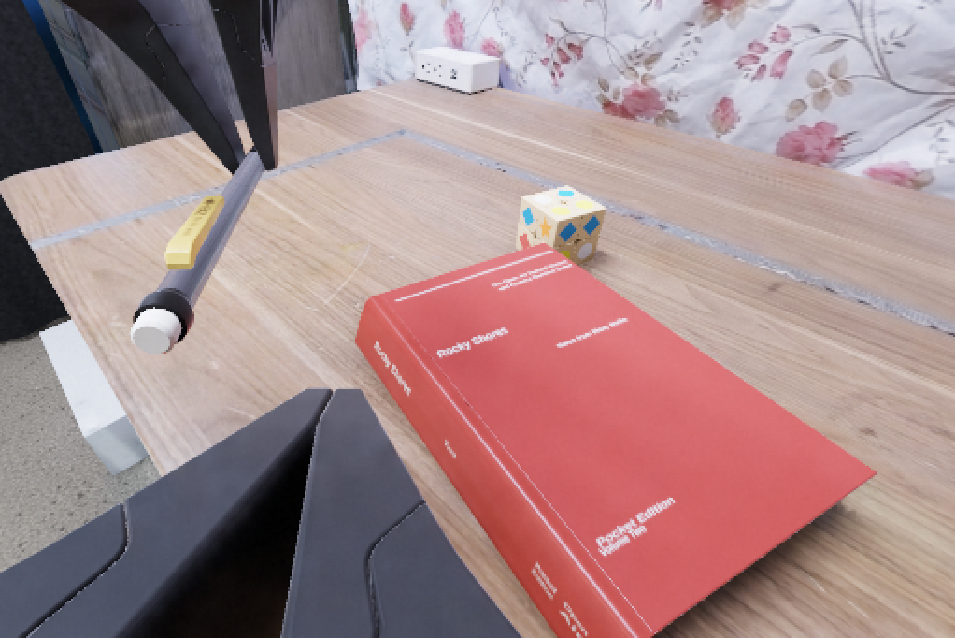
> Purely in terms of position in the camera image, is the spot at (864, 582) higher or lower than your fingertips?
Lower.
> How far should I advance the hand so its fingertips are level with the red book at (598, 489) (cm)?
10.7 centimetres.
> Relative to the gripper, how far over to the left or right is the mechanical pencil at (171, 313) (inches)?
1.4 inches to the left.
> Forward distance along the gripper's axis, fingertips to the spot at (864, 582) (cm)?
9.4 centimetres.
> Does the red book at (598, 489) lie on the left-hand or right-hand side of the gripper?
Right.
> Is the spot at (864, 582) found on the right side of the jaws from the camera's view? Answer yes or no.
Yes.
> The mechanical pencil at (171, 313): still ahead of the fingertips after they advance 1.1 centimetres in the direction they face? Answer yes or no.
Yes.
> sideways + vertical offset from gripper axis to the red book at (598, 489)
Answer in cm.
9.4 centimetres to the right / 10.4 centimetres down.
